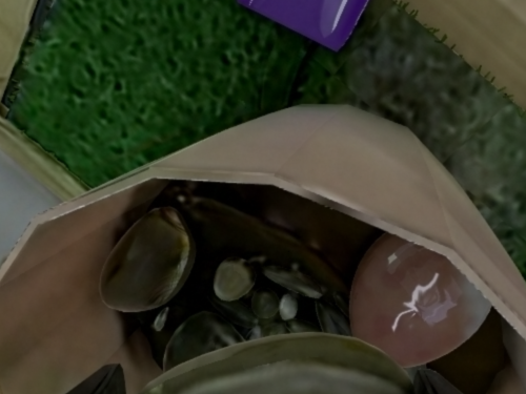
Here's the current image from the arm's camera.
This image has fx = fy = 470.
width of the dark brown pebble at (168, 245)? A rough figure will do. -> about 5 cm
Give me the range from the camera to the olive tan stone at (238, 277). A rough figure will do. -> about 21 cm
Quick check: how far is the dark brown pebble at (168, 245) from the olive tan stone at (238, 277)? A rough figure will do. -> about 3 cm
